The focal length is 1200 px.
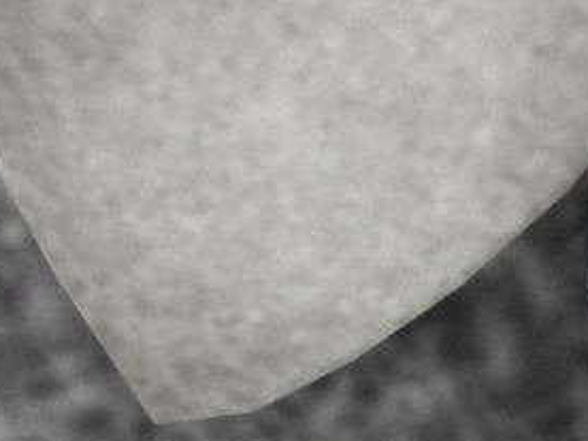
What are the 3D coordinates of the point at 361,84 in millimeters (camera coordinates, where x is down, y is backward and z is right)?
(-8, -71, 4)

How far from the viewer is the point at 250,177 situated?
0.243 ft

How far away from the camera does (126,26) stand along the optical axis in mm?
71

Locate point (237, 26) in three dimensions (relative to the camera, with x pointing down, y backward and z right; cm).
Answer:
(-1.1, -7.1, -0.3)

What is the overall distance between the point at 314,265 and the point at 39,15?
0.022m

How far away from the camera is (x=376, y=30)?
0.070 metres

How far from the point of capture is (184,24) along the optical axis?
0.071 metres

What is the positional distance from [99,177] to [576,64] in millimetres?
29

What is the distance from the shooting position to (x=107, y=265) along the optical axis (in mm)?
77

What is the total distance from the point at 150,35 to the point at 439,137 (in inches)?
0.71

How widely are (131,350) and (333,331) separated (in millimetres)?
13

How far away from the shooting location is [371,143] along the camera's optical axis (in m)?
0.073

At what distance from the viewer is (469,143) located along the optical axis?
72 millimetres

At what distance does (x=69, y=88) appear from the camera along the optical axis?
0.073m

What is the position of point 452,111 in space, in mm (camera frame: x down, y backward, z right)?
(-6, -72, 9)

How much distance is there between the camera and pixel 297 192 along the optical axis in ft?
0.243

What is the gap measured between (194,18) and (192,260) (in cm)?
1.5
